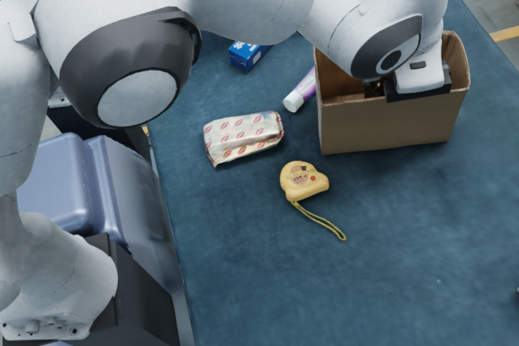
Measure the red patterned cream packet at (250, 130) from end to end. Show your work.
True size ≈ 15.5 cm
Edges: (204, 147), (281, 120)
Size in pixels = sqrt((281 - 204)^2 + (147 - 120)^2) = 82 px
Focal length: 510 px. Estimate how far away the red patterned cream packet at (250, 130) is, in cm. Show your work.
Distance = focal length * true size / size in pixels = 510 * 15.5 / 82 = 96.4 cm
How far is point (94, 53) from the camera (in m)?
0.372
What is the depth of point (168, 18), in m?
0.391
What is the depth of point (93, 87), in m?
0.377
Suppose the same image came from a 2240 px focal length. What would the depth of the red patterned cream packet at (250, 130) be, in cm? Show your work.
Distance = focal length * true size / size in pixels = 2240 * 15.5 / 82 = 423.4 cm
